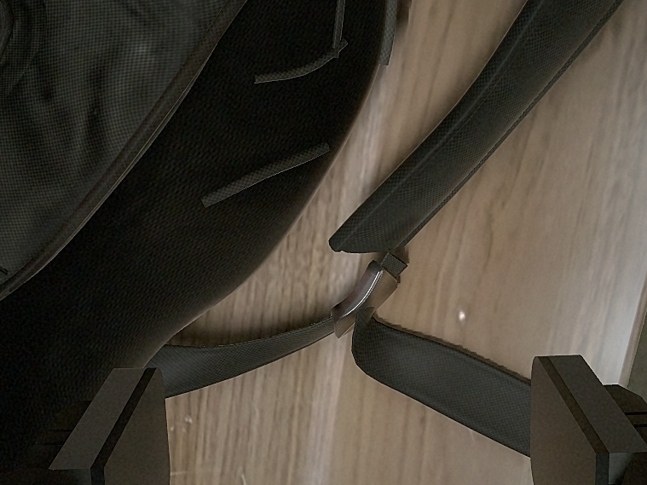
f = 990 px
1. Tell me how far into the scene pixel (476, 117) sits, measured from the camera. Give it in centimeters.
32.7 cm
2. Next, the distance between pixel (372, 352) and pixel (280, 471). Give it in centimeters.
8.0 cm
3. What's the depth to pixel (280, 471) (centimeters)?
43.0 cm
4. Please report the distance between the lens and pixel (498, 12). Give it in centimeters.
34.5 cm
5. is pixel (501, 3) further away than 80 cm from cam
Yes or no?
no
